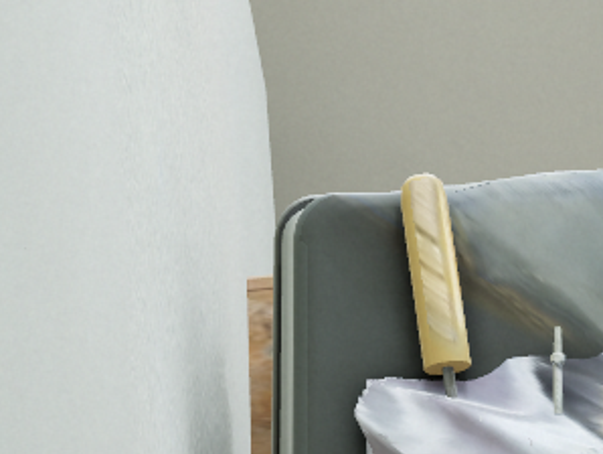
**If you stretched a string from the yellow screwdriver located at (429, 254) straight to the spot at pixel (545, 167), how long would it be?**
96cm.

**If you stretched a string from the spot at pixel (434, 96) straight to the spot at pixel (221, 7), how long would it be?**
54cm.

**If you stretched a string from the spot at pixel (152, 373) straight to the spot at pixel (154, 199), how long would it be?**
10cm.

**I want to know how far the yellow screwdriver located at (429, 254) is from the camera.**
126cm.

